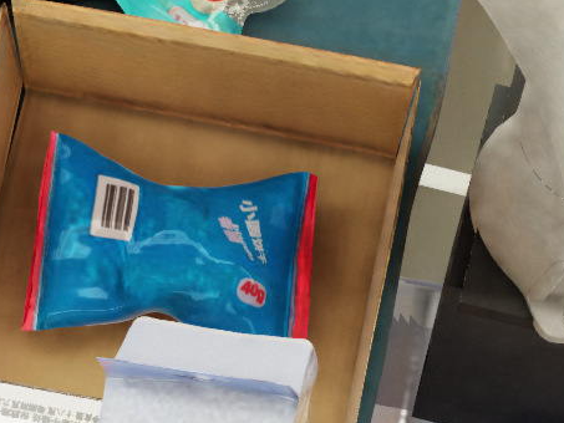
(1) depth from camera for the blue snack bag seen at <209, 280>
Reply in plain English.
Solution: Looking through the camera, the blue snack bag seen at <209, 280> is about 5.2 feet away.
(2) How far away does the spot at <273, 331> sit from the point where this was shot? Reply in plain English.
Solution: In this image, the depth of the spot at <273, 331> is roughly 5.3 feet.
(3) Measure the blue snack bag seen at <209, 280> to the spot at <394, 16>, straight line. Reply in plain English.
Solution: The distance of the blue snack bag seen at <209, 280> from the spot at <394, 16> is about 0.8 feet.
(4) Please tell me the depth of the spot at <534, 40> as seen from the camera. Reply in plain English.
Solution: From the lens, the spot at <534, 40> is about 4.1 feet away.
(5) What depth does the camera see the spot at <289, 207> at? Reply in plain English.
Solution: The picture puts the spot at <289, 207> at a depth of 5.4 feet.
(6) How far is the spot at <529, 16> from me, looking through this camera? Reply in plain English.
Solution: The spot at <529, 16> lies at roughly 4.1 feet from the camera.
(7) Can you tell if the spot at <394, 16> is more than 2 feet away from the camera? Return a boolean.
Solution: True
